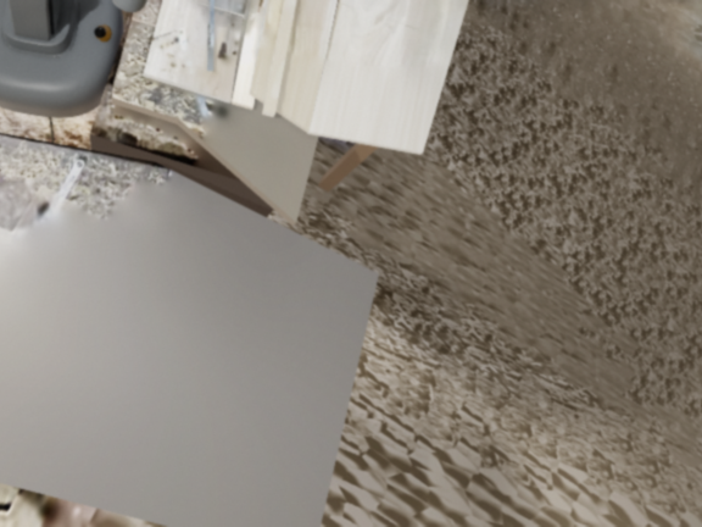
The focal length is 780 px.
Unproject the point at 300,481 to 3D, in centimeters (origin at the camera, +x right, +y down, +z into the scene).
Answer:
(-14.7, 63.2, 225.5)

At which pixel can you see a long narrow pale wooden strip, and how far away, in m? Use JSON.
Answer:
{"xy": [277, 81], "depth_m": 2.294}

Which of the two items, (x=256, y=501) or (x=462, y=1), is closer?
(x=256, y=501)

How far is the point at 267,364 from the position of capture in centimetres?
227.9

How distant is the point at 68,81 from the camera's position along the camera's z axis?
267.2 cm

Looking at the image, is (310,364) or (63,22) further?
(63,22)

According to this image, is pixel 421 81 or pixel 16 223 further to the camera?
pixel 421 81

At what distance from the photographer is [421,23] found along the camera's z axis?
2505 mm

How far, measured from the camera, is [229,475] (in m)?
2.197

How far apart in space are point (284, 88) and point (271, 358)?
80.6 centimetres

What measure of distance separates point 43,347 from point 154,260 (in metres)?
0.387

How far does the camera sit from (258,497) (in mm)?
2212

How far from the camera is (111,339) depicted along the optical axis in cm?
215.8

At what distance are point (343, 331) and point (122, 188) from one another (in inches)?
30.66

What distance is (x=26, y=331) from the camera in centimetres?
209.4

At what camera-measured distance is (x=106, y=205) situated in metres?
2.211

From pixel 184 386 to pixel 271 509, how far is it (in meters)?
0.431

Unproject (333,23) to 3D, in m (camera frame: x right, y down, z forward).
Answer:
(-0.056, -0.748, 2.432)

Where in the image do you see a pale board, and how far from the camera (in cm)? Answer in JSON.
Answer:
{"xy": [394, 98], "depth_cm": 243.7}
